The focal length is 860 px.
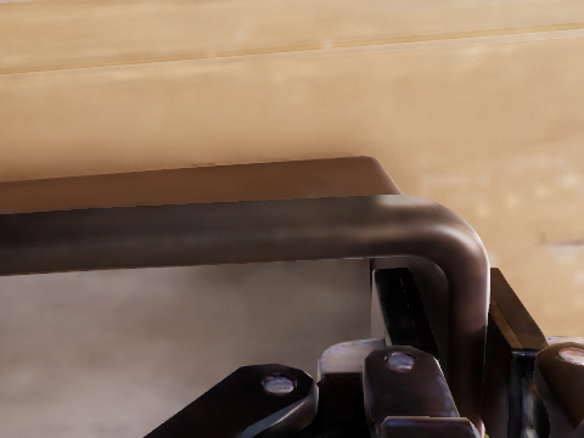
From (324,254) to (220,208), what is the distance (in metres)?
0.018

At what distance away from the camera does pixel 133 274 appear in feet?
0.655

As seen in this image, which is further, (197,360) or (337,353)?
(197,360)

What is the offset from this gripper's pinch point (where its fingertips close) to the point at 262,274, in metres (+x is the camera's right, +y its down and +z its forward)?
(-0.035, -0.007, 0.026)

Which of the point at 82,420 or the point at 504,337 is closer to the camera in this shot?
the point at 504,337

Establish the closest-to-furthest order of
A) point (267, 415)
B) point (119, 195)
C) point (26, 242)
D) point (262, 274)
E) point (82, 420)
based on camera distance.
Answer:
1. point (267, 415)
2. point (26, 242)
3. point (119, 195)
4. point (262, 274)
5. point (82, 420)

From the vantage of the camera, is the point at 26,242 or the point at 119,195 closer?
the point at 26,242

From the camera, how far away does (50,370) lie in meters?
0.215

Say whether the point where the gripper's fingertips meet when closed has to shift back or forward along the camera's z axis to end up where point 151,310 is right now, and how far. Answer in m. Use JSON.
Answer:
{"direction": "forward", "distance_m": 0.032}

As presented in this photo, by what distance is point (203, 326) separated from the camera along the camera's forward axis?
208mm

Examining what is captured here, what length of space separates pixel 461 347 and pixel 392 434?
0.049 metres

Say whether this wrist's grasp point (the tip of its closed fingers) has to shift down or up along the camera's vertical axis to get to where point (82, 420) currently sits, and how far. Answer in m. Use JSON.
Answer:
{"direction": "down", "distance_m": 0.032}

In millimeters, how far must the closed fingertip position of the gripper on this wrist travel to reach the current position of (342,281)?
33

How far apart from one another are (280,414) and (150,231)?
1.53 inches

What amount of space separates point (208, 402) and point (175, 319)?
0.090 meters

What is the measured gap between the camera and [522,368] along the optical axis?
136 mm

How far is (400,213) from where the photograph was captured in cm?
13.7

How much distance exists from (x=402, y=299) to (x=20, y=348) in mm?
104

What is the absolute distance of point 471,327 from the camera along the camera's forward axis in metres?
0.145

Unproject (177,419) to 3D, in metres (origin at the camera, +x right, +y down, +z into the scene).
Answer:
(-0.015, 0.026, 0.114)

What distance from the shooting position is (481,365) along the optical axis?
15.0cm

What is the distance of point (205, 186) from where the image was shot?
172 mm

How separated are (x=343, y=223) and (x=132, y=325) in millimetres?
89

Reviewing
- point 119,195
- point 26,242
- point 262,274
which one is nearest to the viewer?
point 26,242

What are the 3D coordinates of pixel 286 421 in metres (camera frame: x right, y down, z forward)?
(-0.001, 0.027, 0.115)

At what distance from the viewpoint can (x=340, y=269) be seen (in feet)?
0.654

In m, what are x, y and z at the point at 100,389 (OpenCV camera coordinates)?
(-0.048, 0.043, 0.218)
